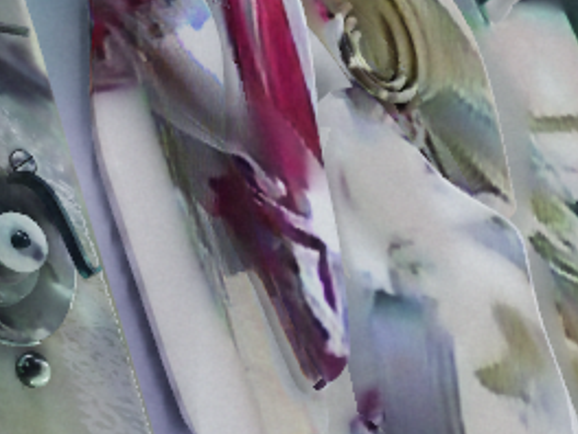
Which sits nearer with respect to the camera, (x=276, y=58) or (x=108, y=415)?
(x=108, y=415)

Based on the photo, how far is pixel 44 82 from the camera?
0.41 meters

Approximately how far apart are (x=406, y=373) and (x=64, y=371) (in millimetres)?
461

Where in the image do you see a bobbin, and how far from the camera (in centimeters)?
(18, 235), 34.8 centimeters

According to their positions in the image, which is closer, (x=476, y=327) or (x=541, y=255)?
(x=476, y=327)

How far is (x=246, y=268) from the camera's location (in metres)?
0.72

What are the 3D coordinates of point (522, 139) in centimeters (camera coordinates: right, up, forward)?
(22.9, 7.6, 113.5)

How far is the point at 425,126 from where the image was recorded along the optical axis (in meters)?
0.95

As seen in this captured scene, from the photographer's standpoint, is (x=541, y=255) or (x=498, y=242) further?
(x=541, y=255)

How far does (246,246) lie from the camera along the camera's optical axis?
0.72 meters

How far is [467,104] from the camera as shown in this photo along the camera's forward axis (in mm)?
949

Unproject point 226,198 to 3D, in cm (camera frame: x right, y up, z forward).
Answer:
(-4.1, 1.2, 73.6)

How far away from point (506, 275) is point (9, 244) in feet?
2.05

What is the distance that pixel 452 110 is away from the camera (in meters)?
0.94

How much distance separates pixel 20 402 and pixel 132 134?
0.41 meters

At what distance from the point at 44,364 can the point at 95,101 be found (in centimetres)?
41.1

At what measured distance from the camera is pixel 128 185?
725 mm

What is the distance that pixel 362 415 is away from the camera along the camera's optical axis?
782 mm
